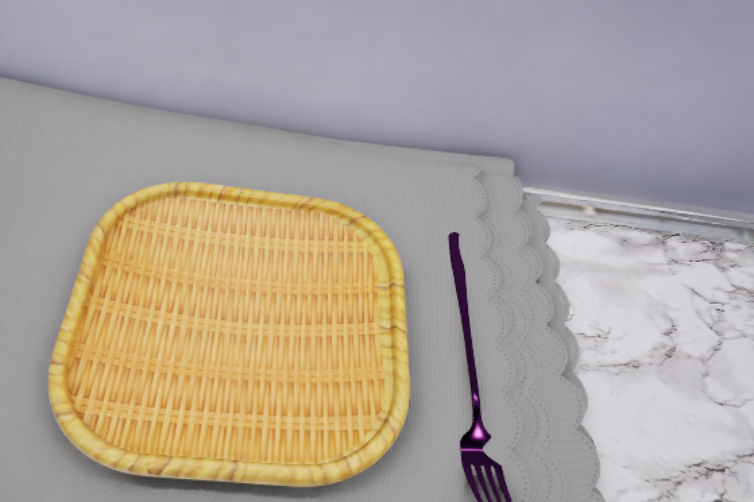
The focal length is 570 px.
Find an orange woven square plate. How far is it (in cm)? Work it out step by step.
Position in the image: (209, 346)
Opposite edges: (62, 321), (407, 345)
Apparent size = sqrt((407 - 62)^2 + (345 - 321)^2) = 346 px
Actual size ≈ 19.8 cm
Distance from the camera = focal length * actual size / apparent size = 570 * 19.8 / 346 = 32.6 cm
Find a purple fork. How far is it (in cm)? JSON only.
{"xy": [471, 454], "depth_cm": 33.6}
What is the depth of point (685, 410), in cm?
38.1
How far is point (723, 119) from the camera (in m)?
0.428
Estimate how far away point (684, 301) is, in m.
0.433
